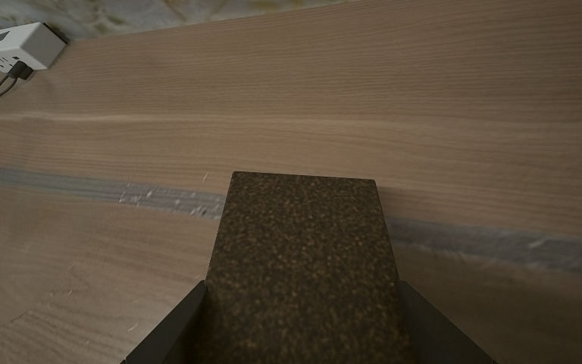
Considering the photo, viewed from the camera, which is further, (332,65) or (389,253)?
(332,65)

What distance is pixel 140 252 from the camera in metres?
0.233

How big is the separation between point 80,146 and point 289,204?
1.110ft

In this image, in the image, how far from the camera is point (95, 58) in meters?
0.420

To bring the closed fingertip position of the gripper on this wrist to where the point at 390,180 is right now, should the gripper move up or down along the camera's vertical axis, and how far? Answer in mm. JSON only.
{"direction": "up", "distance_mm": 43}

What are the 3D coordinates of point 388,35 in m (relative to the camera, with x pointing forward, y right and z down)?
(0.264, 0.099, -0.149)

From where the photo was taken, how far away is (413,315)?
0.084 meters

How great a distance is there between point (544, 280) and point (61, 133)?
513 mm

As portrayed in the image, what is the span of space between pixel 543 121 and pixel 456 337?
0.195 metres

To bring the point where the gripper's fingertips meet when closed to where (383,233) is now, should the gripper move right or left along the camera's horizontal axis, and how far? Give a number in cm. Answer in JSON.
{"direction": "right", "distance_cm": 3.8}

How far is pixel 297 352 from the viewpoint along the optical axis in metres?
0.082

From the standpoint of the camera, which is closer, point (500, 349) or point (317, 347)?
point (317, 347)

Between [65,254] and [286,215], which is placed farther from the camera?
[65,254]

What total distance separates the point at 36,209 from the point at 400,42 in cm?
43.4

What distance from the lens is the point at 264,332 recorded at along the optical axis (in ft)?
0.280

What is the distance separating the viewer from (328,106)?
24.5 cm

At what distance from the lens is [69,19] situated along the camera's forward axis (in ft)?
1.396

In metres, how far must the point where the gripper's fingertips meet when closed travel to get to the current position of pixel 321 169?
0.130

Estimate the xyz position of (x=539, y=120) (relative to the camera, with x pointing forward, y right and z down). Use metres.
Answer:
(0.187, 0.178, -0.044)

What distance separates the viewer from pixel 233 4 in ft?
1.114

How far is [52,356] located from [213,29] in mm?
392

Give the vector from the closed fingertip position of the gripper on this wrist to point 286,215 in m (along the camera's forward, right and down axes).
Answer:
(0.015, -0.005, -0.027)

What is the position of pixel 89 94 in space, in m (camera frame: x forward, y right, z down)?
(0.376, -0.292, -0.126)

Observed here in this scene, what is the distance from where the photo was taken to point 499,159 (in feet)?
0.600

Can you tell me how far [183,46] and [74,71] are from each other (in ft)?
0.678

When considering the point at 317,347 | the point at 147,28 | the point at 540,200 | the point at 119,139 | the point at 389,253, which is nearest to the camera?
the point at 317,347

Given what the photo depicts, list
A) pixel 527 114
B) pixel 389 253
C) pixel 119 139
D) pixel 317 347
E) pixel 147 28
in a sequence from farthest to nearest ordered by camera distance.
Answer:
pixel 147 28, pixel 119 139, pixel 527 114, pixel 389 253, pixel 317 347
